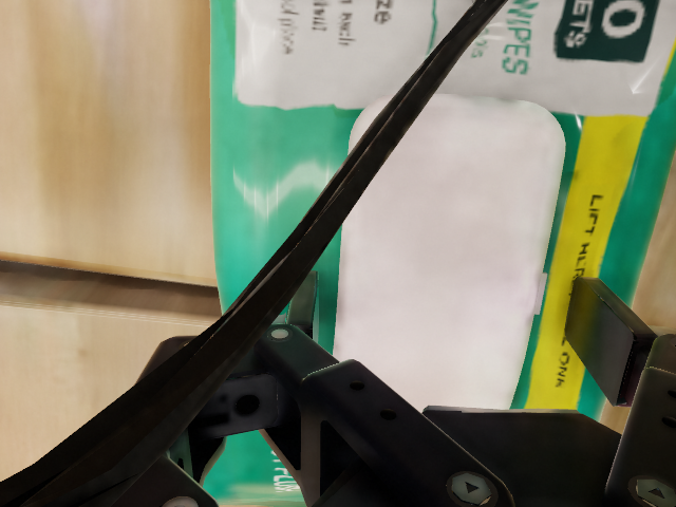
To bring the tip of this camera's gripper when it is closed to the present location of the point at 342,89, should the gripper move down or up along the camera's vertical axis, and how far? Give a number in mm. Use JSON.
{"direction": "up", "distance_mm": 56}

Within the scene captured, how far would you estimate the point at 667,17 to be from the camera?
0.133m

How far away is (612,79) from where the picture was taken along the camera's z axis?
0.138 m

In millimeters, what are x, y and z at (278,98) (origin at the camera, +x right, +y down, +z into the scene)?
(-16, -42, 138)

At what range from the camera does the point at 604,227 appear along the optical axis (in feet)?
0.508

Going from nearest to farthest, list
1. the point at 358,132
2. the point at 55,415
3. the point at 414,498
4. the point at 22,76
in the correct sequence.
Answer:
the point at 414,498 → the point at 358,132 → the point at 22,76 → the point at 55,415

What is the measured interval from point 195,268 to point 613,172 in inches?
5.83

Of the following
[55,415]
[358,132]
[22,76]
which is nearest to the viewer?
[358,132]

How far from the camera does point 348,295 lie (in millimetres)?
159

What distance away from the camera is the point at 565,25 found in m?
0.133

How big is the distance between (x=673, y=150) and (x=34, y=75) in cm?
20.4

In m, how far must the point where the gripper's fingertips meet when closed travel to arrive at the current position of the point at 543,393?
0.051

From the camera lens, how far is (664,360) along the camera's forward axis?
4.27 inches

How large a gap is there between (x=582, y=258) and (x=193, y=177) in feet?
0.441

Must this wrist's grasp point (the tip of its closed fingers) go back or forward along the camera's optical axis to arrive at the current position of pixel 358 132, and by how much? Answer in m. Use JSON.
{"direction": "back", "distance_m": 0.031}

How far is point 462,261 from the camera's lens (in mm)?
153

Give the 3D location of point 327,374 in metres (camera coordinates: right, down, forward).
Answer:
(-0.002, 0.022, 0.095)

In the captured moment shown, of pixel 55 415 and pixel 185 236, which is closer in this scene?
pixel 185 236

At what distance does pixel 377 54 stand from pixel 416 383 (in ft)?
0.339

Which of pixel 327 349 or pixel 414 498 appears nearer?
pixel 414 498

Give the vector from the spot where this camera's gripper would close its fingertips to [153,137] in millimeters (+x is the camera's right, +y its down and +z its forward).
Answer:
(-99, -52, 11)

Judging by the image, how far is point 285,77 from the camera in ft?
0.449

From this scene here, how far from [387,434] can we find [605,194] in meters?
0.109

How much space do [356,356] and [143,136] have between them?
107 mm

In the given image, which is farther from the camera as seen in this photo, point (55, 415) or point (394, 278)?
point (55, 415)

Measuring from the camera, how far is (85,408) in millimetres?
223

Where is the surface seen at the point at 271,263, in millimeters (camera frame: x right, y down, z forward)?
(-8, 1, 63)
